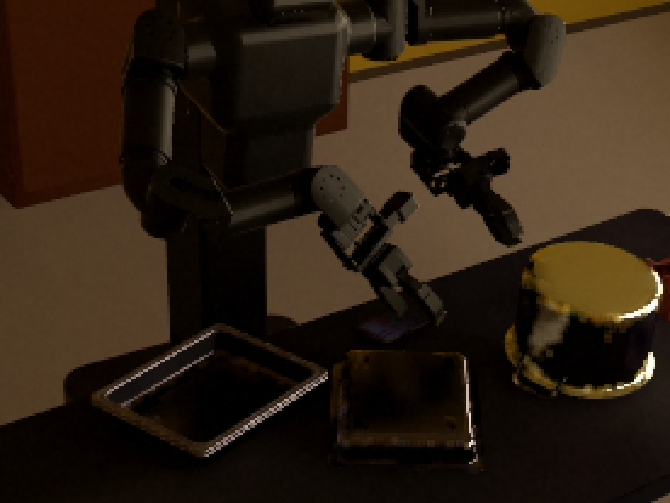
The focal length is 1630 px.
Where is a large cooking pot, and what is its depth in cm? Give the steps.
Pixel: (610, 338)
Opposite edges: (575, 398), (591, 243)
Span in pixels = √((591 - 575)² + (398 - 243)²) = 156 px
Physical span ≈ 29.4 cm
Distance from the camera = focal length · physical span / span in pixels = 1630 · 29.4 / 156 = 307.2 cm
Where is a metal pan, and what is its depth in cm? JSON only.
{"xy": [229, 402], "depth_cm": 281.0}
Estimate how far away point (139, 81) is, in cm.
271.8
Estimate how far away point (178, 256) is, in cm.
334.4
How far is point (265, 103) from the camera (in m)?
2.89
